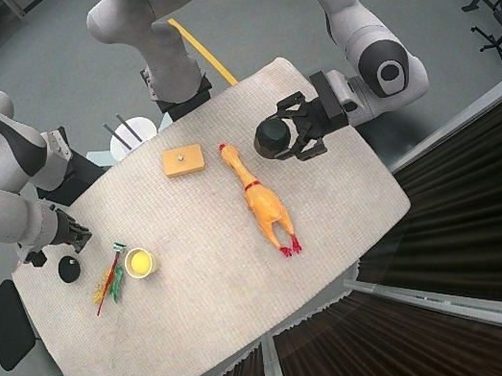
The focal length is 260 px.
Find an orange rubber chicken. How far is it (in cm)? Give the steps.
Position in the image: (273, 210)
Endpoints: (248, 205), (273, 191)
Apparent size = sqrt((273 - 248)^2 + (205 - 191)^2) = 29 px
Physical size ≈ 7.1 cm
Depth = focal length * physical size / apparent size = 260 * 7.1 / 29 = 63.7 cm
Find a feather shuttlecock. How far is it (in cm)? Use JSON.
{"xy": [102, 291], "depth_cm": 66.1}
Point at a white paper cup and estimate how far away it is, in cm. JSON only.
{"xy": [129, 262], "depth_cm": 61.0}
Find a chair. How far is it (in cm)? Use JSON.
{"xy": [13, 322], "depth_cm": 94.0}
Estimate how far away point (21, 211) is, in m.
0.334
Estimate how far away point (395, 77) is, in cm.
29.5
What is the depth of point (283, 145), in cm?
48.3
